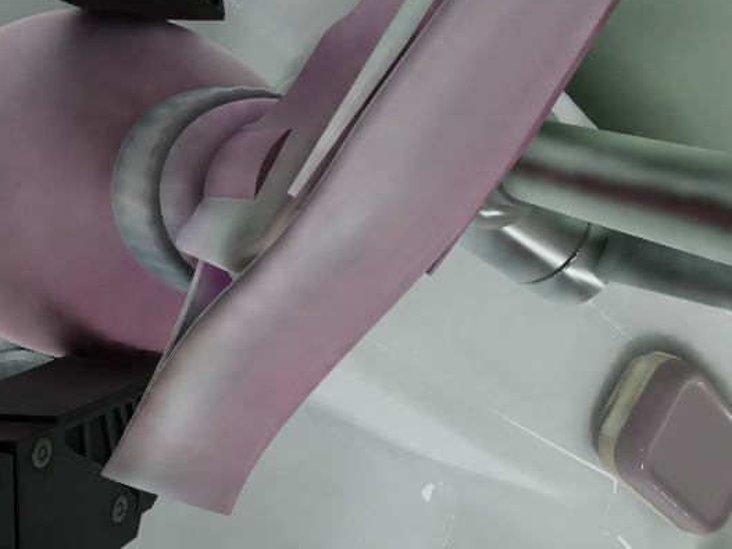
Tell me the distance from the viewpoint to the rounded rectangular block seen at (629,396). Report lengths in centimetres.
That's 41.0 cm.
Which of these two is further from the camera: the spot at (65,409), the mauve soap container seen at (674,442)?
The mauve soap container seen at (674,442) is more distant.
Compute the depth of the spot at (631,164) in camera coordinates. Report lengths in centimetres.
Depth: 17.8 cm.
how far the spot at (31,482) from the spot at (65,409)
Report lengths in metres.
Approximately 0.014 m.
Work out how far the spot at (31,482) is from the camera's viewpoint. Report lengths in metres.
The camera is 0.135 m from the spot at (31,482).
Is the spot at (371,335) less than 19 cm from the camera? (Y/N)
N
